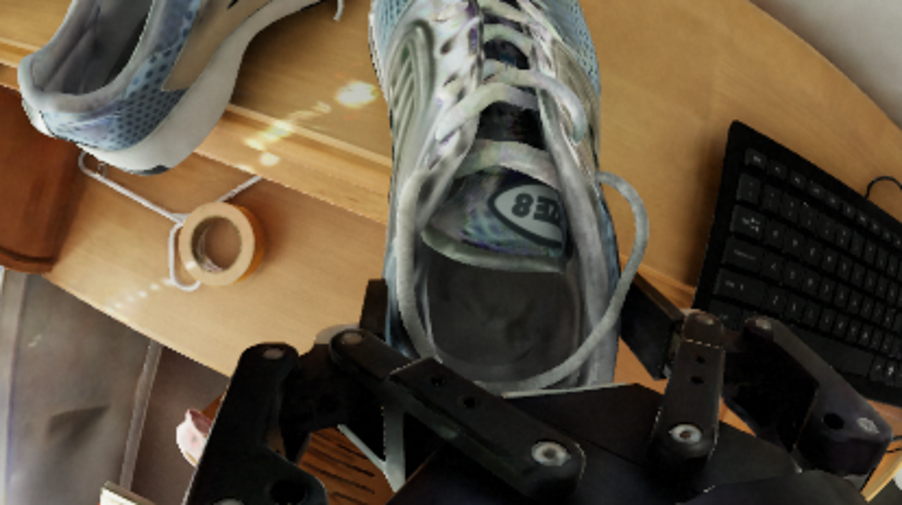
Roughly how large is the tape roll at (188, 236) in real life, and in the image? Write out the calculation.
True size: about 11.4 cm
Edges: (222, 202), (222, 284)
Size in the image = 284 - 202 = 82 px
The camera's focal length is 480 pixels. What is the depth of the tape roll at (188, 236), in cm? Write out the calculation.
Depth = focal length * true size / size in the image = 480 * 11.4 / 82 = 66.7 cm
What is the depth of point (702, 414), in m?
0.071
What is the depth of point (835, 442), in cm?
6.1
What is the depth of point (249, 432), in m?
0.081
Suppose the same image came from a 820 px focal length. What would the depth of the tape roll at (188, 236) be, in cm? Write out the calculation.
Depth = focal length * true size / size in the image = 820 * 11.4 / 82 = 114.0 cm
